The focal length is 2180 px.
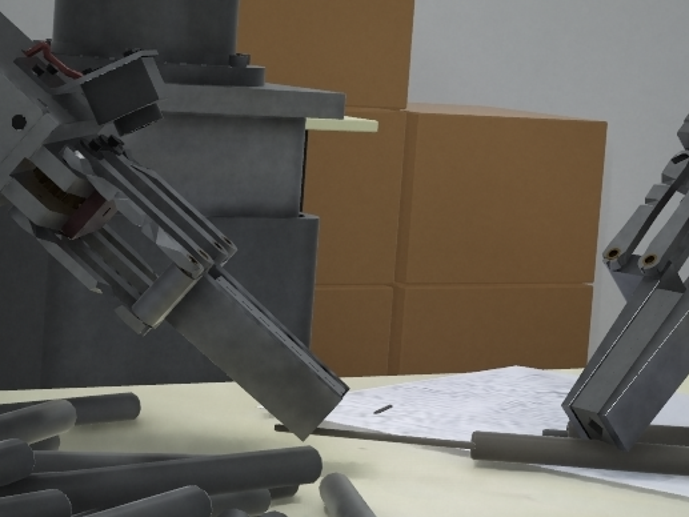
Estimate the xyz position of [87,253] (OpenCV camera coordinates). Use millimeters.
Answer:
(-90, -2, 766)

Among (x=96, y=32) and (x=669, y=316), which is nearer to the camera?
(x=669, y=316)

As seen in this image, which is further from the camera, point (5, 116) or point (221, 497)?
point (5, 116)

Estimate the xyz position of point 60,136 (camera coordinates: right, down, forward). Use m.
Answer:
(-0.098, -0.042, 0.759)

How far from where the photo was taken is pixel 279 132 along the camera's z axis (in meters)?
1.18

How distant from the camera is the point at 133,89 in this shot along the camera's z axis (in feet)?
2.50

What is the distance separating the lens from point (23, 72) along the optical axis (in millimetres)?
765

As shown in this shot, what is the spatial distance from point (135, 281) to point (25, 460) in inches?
9.46

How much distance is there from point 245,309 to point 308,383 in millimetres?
34

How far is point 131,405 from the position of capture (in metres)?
0.84

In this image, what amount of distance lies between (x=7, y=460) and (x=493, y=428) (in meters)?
0.35

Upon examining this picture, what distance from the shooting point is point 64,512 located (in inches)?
21.45

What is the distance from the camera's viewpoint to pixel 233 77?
1.17 metres

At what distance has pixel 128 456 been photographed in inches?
26.11

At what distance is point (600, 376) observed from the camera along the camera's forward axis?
80.5 cm

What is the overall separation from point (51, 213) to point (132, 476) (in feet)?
0.62
